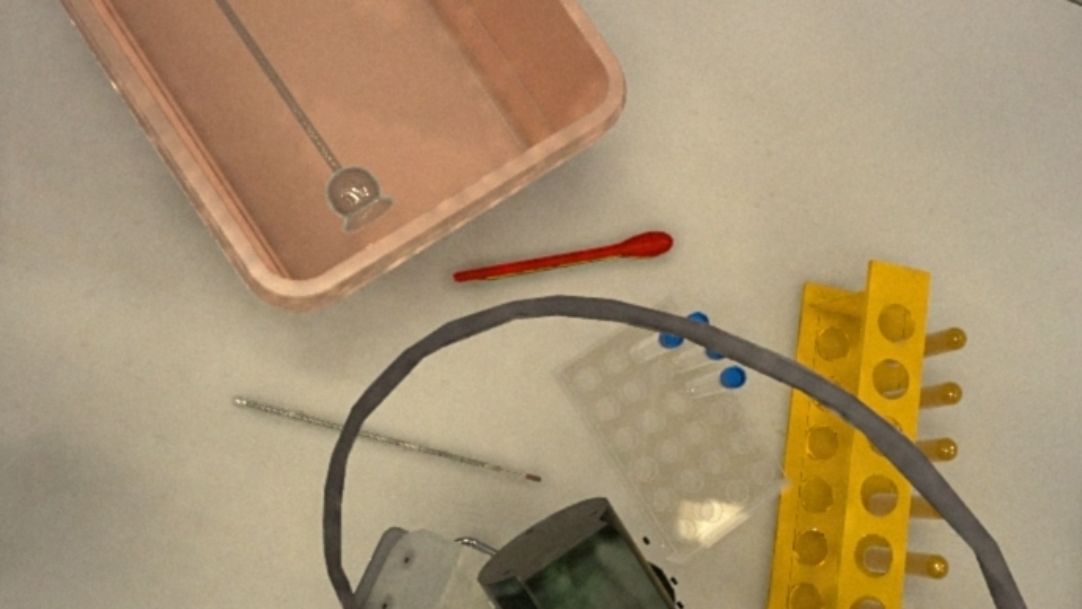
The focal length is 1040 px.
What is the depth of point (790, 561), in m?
0.636
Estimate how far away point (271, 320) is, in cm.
60.6
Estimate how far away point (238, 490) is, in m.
0.582
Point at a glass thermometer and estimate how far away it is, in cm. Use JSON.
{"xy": [414, 447], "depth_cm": 60.2}
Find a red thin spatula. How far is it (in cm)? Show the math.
Pixel: (648, 244)
Endpoints: (453, 277), (672, 240)
Size in pixels = sqrt((672 - 453)^2 + (277 - 240)^2) = 222 px
Actual size ≈ 14.1 cm
Depth = focal length * actual size / size in pixels = 1040 * 14.1 / 222 = 66.1 cm
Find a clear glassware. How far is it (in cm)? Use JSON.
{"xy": [353, 184], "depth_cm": 60.0}
